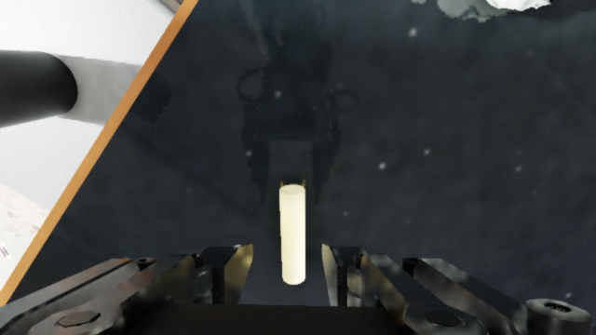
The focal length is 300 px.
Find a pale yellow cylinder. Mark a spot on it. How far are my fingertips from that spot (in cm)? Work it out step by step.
Where the fingertips would meet: at (287, 250), depth ≈ 15.3 cm
Pale yellow cylinder: at (292, 209), depth ≈ 16.1 cm
Forward = object depth - fingertip depth = 16.1 - 15.3 = 0.8 cm
Right of the fingertips ≈ 0.3 cm
Down from the fingertips ≈ -2.0 cm
Total distance = √(forward² + right² + down²) = √(0.8² + 0.3² + (-2.0)²) = 2.2 cm
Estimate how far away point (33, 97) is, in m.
0.523
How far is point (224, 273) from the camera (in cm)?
9.4
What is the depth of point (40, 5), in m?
0.574
